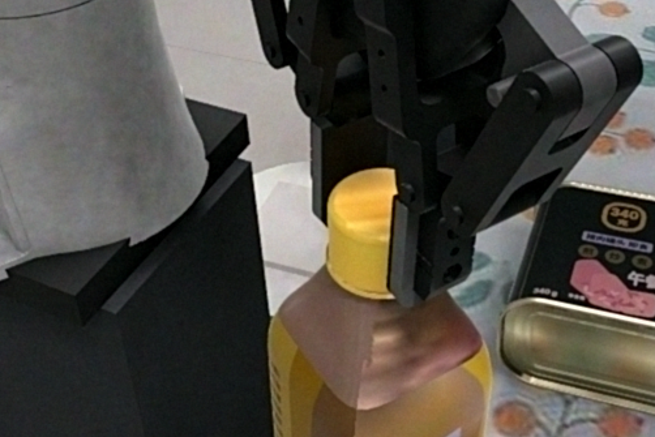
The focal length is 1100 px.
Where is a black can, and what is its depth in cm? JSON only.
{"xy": [651, 324], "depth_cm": 46.7}
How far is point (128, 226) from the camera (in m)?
0.589
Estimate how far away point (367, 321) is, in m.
0.314
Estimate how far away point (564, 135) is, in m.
0.227
